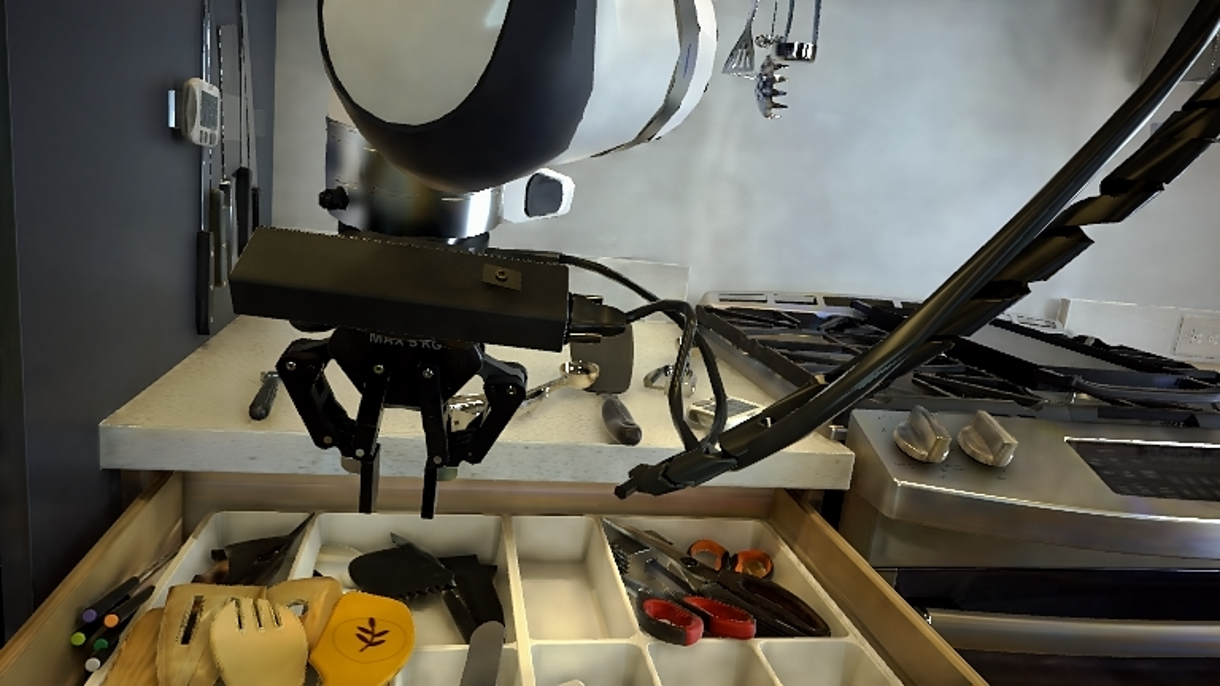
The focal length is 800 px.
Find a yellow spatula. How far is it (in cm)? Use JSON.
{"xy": [364, 626], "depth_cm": 58.4}
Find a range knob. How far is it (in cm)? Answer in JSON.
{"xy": [998, 442], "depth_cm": 76.3}
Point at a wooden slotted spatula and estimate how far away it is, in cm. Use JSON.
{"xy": [274, 666], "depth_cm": 53.6}
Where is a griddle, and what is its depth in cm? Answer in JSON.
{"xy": [1136, 380], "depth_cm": 97.1}
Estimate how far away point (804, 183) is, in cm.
141.0
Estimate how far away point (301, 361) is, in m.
0.43
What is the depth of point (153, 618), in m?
0.57
